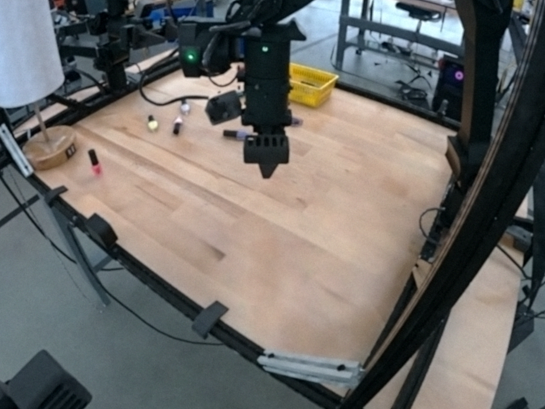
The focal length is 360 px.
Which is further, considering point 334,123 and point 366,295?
point 334,123

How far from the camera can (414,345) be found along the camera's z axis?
8.33 inches

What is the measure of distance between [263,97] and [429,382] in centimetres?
40.8

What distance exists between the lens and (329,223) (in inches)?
22.84

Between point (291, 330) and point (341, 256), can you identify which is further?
point (341, 256)

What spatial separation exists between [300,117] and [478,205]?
0.725 m

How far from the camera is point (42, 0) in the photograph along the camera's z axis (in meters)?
0.478

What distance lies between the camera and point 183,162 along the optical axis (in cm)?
69.2

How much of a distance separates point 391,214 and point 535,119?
50.3 cm

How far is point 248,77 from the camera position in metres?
0.413

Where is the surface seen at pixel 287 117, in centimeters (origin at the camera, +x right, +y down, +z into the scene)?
(2.0, -11.0, 44.4)

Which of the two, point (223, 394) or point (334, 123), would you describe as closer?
point (334, 123)

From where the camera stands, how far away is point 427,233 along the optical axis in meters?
0.569

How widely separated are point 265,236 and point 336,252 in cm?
11.3

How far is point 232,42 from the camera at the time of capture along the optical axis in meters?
0.387

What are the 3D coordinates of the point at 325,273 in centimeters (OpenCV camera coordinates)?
(7.7, 9.8, 50.6)

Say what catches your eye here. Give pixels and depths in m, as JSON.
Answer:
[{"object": "yellow plastic basket", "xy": [313, 101], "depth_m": 0.889}, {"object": "table lamp", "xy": [22, 35], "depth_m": 0.470}]

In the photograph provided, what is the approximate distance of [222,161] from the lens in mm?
696
